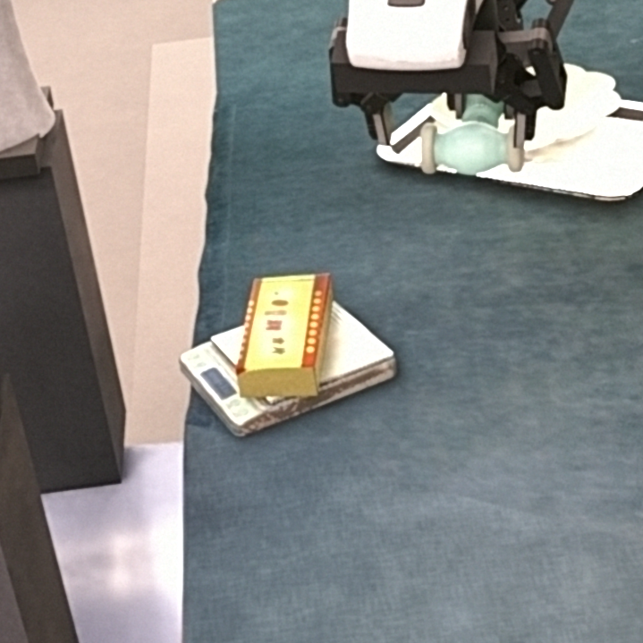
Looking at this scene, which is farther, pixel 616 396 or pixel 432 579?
pixel 616 396

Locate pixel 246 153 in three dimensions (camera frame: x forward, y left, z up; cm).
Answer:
(132.3, 7.0, 15.7)

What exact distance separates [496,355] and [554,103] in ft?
0.633

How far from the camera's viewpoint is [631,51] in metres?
1.436

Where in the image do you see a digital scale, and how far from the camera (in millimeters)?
[373,360], 971 millimeters

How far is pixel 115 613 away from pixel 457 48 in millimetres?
801

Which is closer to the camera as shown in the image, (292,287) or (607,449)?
(607,449)

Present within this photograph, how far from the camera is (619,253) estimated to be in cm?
109.5

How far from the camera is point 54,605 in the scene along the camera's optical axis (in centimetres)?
110.0

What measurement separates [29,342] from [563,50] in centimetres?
62.6

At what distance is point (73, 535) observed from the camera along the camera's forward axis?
1.486 m

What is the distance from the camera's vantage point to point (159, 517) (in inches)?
58.88

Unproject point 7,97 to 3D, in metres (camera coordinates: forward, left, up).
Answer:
(1.335, 0.297, 0.211)

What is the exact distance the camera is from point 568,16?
1.538 m

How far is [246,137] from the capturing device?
135.4 centimetres

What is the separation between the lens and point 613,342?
0.992 meters

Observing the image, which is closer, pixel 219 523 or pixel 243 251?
pixel 219 523

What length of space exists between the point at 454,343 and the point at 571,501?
191 mm
